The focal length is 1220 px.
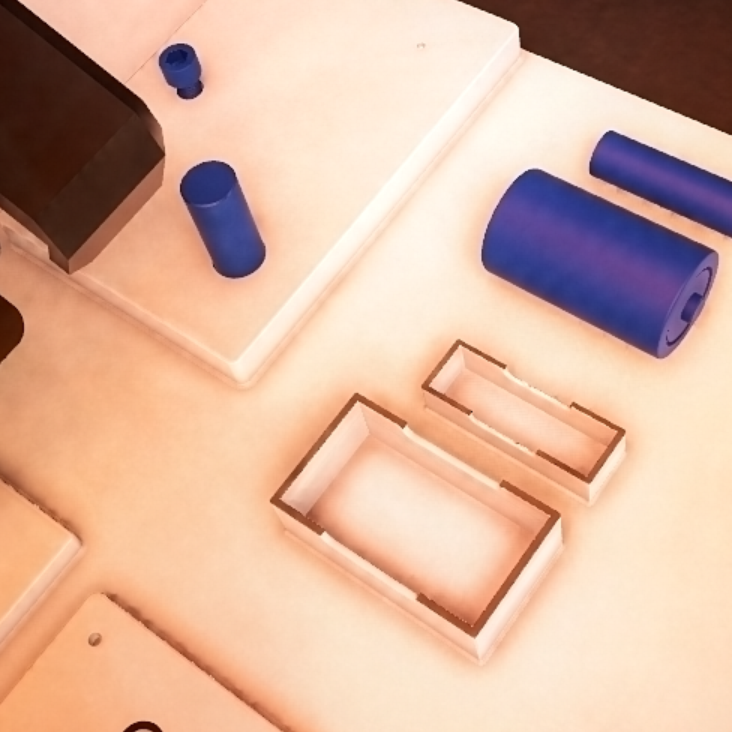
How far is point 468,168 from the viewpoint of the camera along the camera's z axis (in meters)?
0.390

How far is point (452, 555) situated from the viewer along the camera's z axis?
1.070 feet

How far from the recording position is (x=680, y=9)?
417 mm

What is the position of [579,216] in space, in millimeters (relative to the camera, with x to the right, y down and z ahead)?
(58, -41, 334)

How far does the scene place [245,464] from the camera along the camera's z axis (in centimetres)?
35.0

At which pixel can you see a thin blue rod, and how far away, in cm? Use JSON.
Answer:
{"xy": [621, 155], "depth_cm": 36.5}

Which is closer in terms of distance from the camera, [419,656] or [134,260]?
[419,656]

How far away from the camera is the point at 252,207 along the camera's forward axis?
379 mm

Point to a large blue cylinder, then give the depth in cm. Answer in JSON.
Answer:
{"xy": [609, 291], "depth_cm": 32.7}

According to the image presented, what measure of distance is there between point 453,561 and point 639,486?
5.4 centimetres

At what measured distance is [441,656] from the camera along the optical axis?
313 millimetres

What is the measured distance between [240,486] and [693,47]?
0.693 ft

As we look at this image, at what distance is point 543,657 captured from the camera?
0.309 m

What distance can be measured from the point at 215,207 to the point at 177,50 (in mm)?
87

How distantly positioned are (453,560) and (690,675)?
0.218 feet

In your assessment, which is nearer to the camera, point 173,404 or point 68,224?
point 68,224

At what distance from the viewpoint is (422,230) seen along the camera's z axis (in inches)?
15.00

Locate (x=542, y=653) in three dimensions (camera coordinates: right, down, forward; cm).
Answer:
(4.5, 7.3, 31.0)

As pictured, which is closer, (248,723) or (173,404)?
(248,723)
